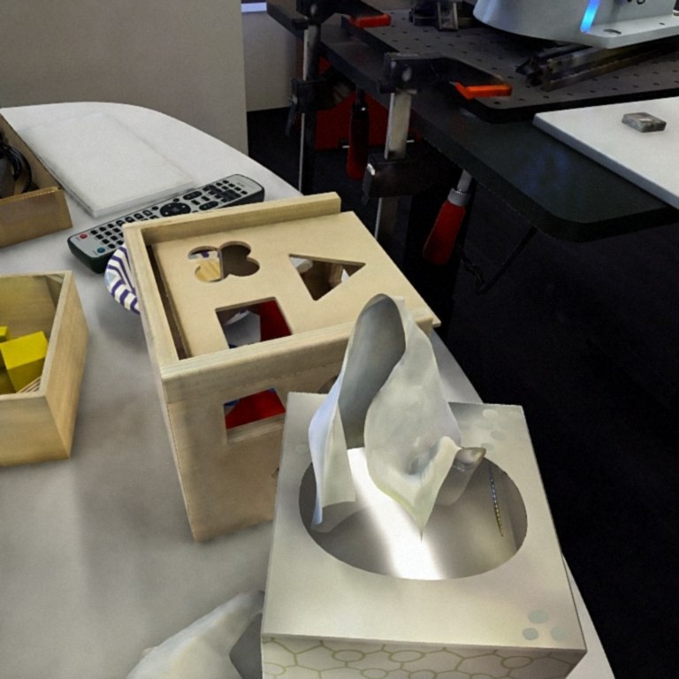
How distant is the white rectangular slab seen at 124,163 from the spot at 13,590 (mm)? Number only.
508
Looking at this photo, would you say the white rectangular slab seen at 124,163 is nearer to the camera than the tissue seen at 404,412? Answer yes or no.
No.
What depth would a depth sensor at the camera report for the spot at 420,589 (mm)? Number only.
219
Quick one: the spot at 362,325 or the spot at 13,590, which is farther out from the camera?
spot at 13,590
distance camera the spot at 670,543
Report lengths in mm. Number only.
1239
Ranking the spot at 42,432 and the spot at 661,301 by distance from the camera, which comes out farther?
spot at 661,301
Say how far the tissue seen at 404,412 is from the spot at 670,543. Report lengths in mm. Number only.
1254
